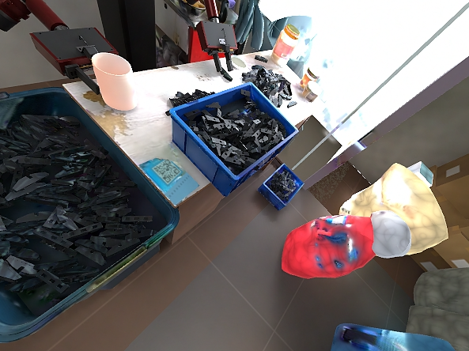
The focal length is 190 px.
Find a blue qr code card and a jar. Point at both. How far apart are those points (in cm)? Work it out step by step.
Blue qr code card: at (175, 190), depth: about 52.0 cm
Jar: at (287, 45), depth: about 97.2 cm
Gap across the image: about 83.4 cm
Depth gap = 97.2 - 52.0 = 45.2 cm
Straight-line distance = sqrt(gap across the image^2 + depth gap^2) = sqrt(83.4^2 + 45.2^2) = 94.9 cm
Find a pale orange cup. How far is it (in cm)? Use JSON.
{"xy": [113, 92], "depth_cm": 49.8}
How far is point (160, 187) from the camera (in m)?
0.51
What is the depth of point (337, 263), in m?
1.03
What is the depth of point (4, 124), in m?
0.51
